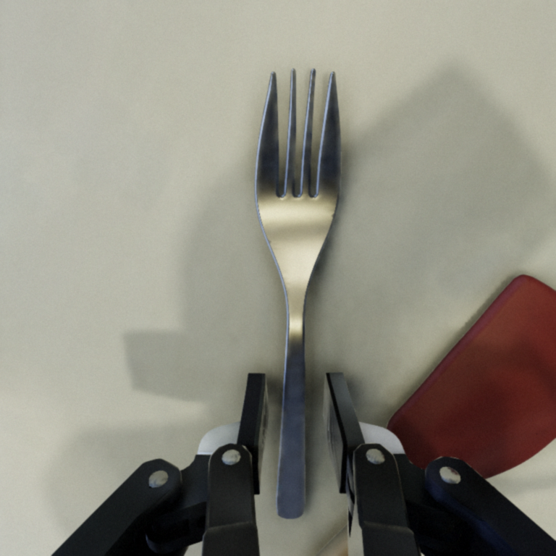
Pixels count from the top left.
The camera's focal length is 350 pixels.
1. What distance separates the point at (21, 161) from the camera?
0.114 metres
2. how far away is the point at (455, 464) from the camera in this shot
0.095 metres
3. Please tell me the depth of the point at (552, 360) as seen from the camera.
0.128 metres
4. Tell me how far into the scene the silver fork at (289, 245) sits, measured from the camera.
0.121 metres
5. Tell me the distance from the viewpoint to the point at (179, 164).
0.115 metres
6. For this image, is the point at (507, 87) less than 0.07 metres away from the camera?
no
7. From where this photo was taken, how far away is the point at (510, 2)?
0.099 metres
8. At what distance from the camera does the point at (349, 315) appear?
0.134 metres
